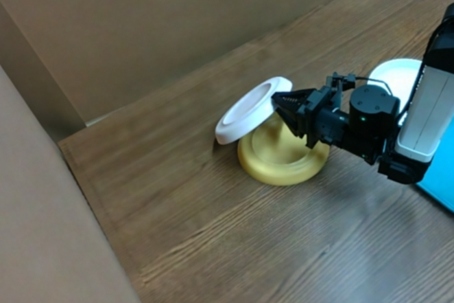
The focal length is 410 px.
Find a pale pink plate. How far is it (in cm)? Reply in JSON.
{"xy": [231, 128], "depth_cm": 73.5}
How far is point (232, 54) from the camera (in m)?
1.011
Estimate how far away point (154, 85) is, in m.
1.002
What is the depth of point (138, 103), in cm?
92.9
